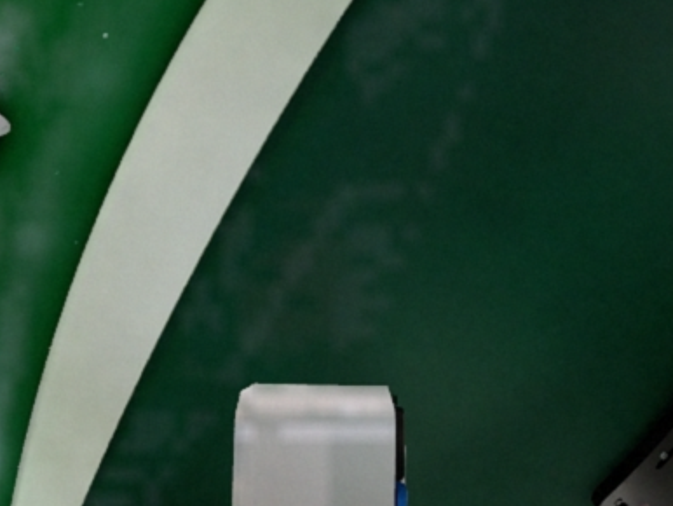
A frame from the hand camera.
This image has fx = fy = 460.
3D dist the surface at (503, 98) to the surface at (576, 395) = 12.5 cm
camera-to-surface at (428, 58) distance = 14.0 cm
closest to lens, the surface at (23, 491) or the surface at (503, 98) = the surface at (503, 98)
the surface at (264, 194) distance from lens = 15.3 cm
the surface at (169, 145) or the surface at (576, 395) farther away = the surface at (576, 395)
